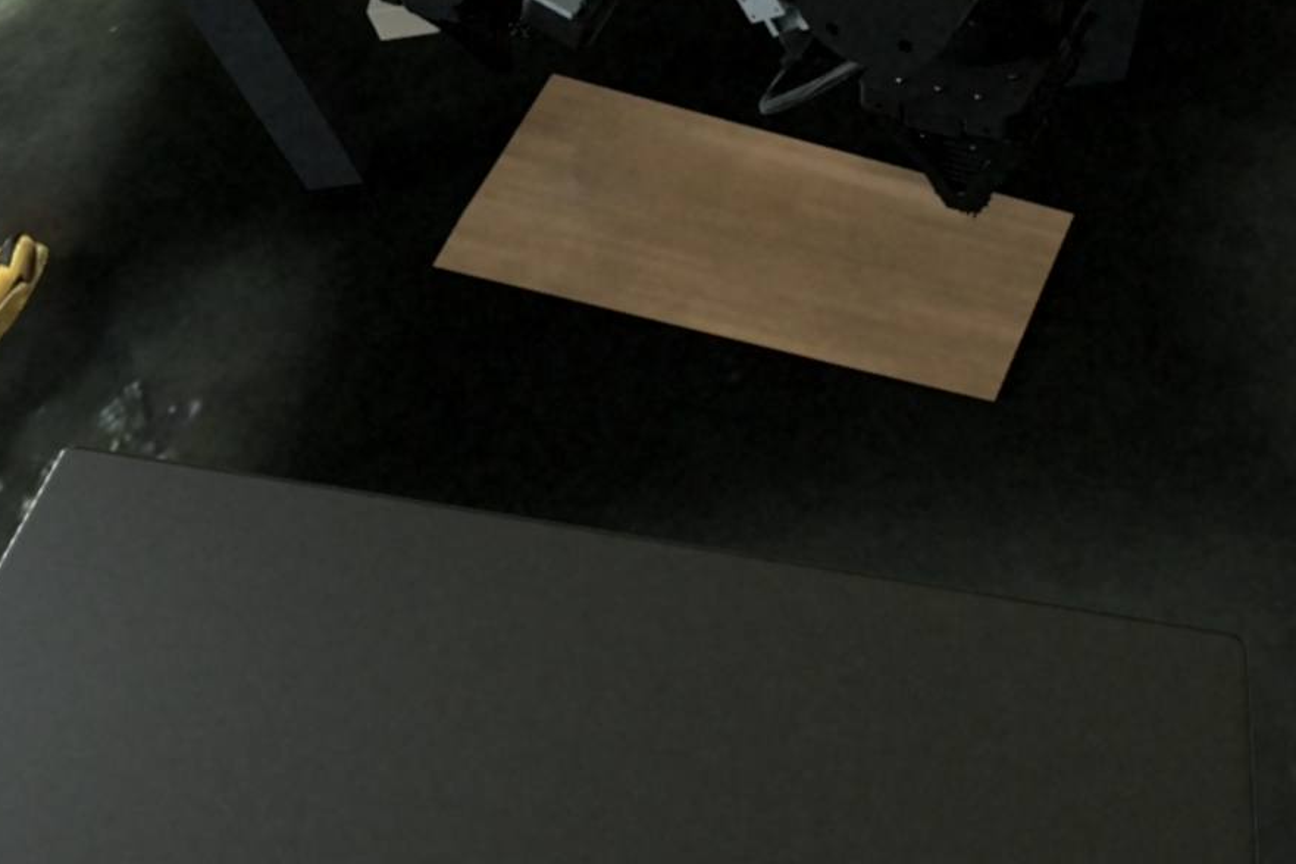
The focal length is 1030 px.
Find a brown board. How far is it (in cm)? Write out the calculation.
Position in the image: (681, 180)
Edge pixels: (492, 169), (1035, 301)
Size in pixels = sqrt((1035 - 492)^2 + (301 - 169)^2) = 559 px
Actual size: about 33.3 cm
Depth = focal length * actual size / size in pixels = 1030 * 33.3 / 559 = 61.4 cm
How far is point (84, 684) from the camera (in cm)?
33.2
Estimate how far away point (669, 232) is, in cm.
60.8
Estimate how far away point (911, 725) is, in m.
0.258
